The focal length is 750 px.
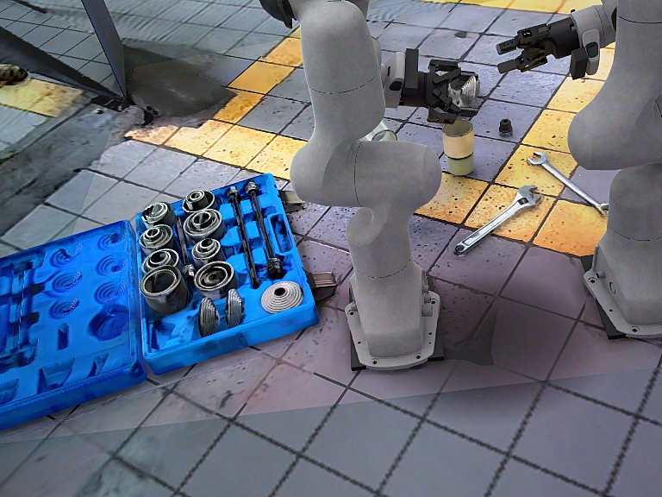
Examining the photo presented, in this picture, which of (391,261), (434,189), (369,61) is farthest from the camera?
(391,261)

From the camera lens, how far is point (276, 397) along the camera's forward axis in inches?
54.11

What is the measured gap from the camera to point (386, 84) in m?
1.513

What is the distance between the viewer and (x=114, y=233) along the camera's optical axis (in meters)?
1.787

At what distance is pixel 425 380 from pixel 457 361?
7.1 centimetres

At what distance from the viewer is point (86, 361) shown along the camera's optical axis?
4.877 feet

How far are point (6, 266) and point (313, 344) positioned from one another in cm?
80.8

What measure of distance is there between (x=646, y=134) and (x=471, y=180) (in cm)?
59.7

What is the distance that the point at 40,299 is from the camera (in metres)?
1.649

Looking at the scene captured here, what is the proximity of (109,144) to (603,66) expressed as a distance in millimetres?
1365

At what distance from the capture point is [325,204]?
1249 mm

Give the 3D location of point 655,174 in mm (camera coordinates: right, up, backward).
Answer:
(529, 120, -1219)

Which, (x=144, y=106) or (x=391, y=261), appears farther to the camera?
(x=144, y=106)

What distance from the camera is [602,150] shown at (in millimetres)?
1151

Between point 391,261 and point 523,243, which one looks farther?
point 523,243

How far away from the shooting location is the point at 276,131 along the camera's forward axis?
2.016 metres

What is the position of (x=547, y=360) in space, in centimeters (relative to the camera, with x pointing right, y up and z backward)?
(38.2, -19.7, -131.6)

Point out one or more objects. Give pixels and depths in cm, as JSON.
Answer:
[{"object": "silver disc", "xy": [469, 88], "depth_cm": 154.9}, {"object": "greenish-grey cylinder", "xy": [461, 164], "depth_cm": 169.6}, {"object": "silver adjustable wrench", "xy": [517, 206], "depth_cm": 160.1}, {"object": "metal sleeve", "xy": [451, 134], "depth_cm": 171.0}]
